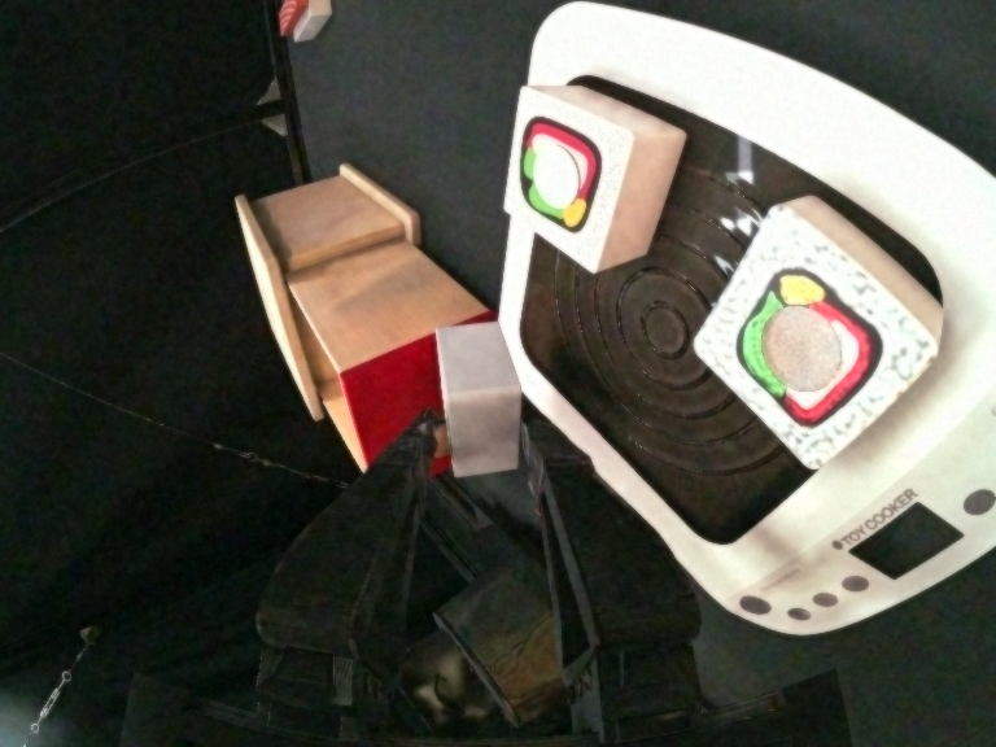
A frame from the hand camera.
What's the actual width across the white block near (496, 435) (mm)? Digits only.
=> 21
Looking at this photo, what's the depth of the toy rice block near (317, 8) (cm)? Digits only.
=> 26.9
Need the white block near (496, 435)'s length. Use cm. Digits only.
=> 4.8
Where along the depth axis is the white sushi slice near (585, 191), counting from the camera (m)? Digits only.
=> 0.095
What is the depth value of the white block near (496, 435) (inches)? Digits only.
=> 5.2
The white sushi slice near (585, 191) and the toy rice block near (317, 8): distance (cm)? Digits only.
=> 36.0
